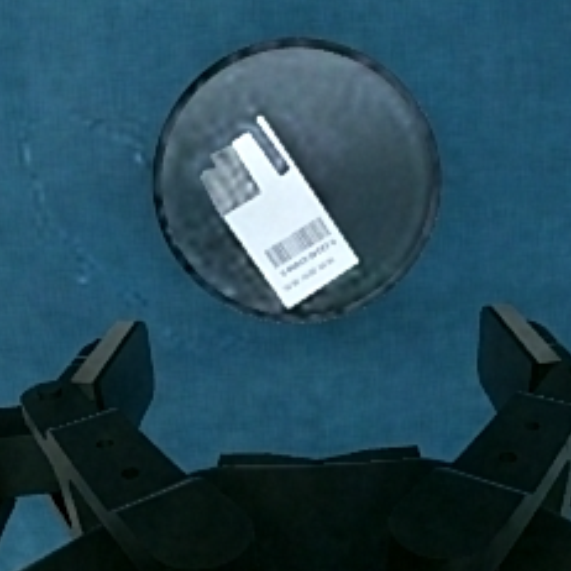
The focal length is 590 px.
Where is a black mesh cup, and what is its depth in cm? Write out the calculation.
Position in the image: (270, 213)
Edges: (153, 180), (441, 180)
Span in the image = 441 - 153 = 288 px
True span ≈ 8.1 cm
Distance = focal length · true span / span in the image = 590 · 8.1 / 288 = 16.6 cm
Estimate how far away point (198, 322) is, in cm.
27.8
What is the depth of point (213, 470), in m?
0.08
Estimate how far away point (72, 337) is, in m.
0.28
